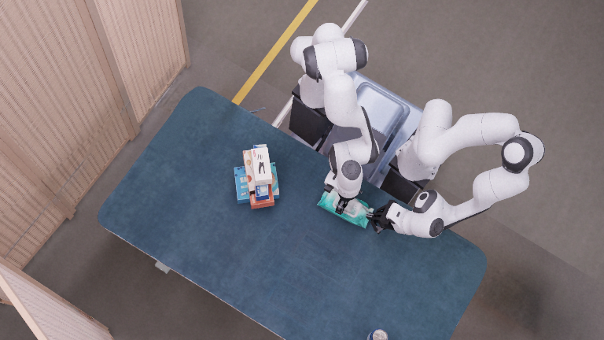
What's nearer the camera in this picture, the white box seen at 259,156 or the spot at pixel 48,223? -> the white box seen at 259,156
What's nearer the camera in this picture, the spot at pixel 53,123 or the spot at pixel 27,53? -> the spot at pixel 27,53
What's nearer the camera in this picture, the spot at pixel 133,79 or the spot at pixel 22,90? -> the spot at pixel 22,90
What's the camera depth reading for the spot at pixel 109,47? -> 9.5 feet
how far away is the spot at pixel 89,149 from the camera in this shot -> 10.7 feet
